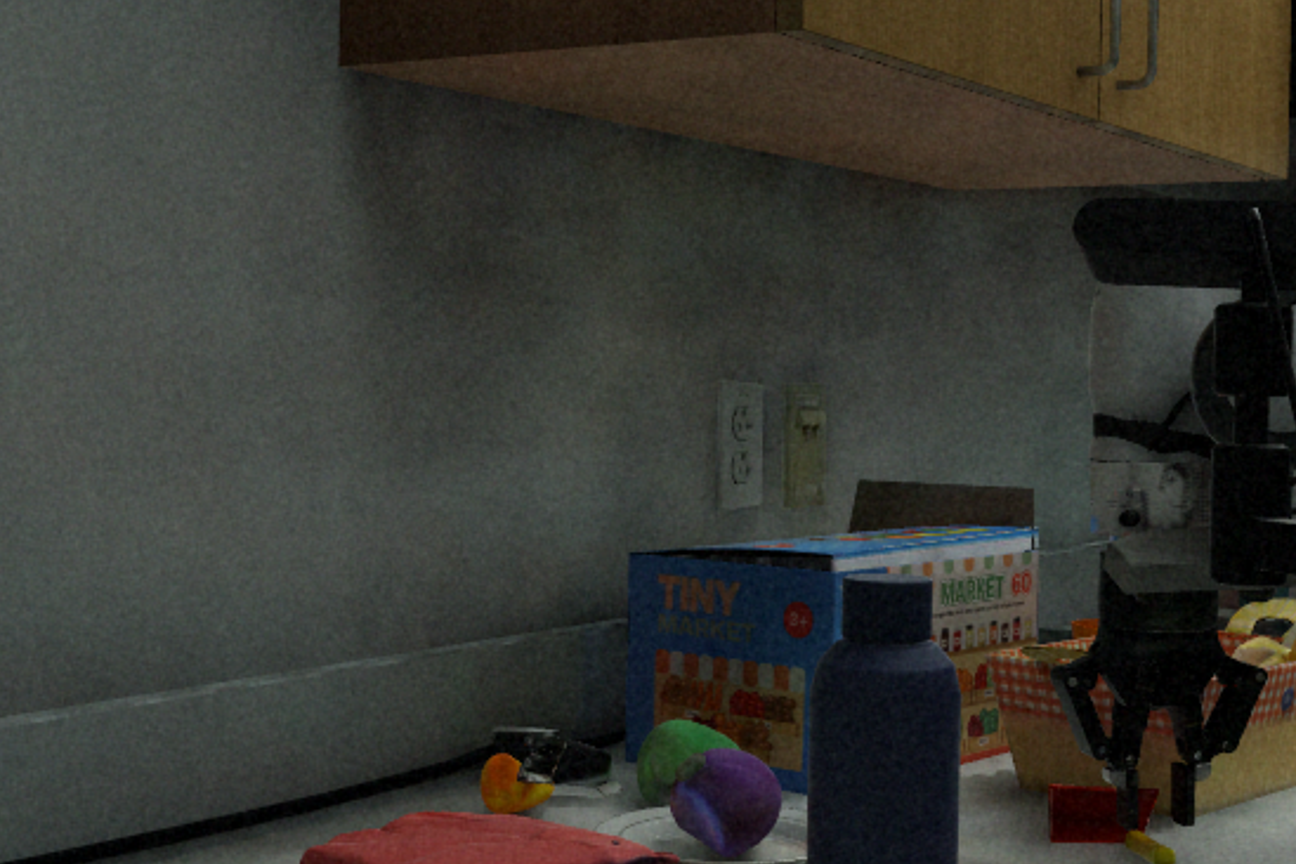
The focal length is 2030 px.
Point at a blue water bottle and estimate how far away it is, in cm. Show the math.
Location: (876, 862)
Endpoints: (807, 824), (958, 827)
Size in pixels = √((958 − 807)² + (827 − 824)²) = 151 px
True size ≈ 7.1 cm
Depth = focal length × true size / size in pixels = 2030 × 7.1 / 151 = 95.5 cm
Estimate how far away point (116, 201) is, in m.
1.20
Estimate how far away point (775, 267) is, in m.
1.85
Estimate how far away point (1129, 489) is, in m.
1.22
